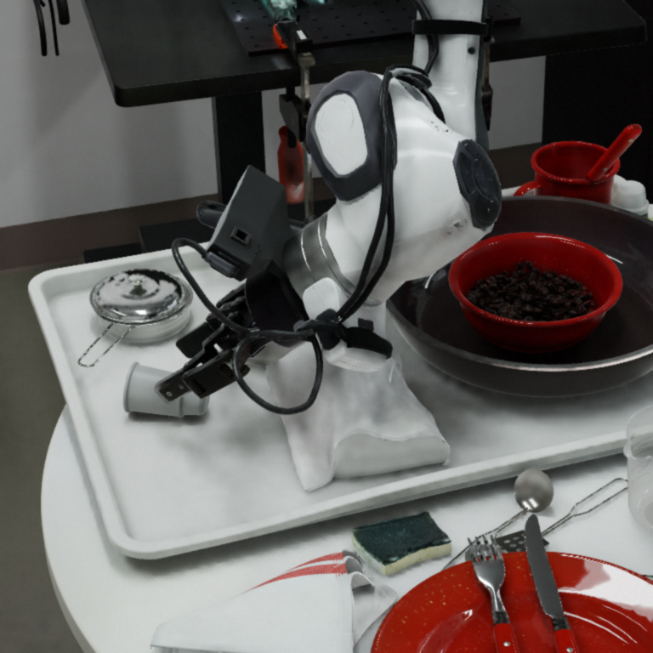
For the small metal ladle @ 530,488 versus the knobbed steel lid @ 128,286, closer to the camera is the small metal ladle.
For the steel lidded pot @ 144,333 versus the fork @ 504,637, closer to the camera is the fork.
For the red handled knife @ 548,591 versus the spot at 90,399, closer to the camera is the red handled knife @ 548,591.
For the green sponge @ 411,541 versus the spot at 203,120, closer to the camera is the green sponge @ 411,541.
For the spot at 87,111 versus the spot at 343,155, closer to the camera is the spot at 343,155.
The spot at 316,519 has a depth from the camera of 1.39 m.
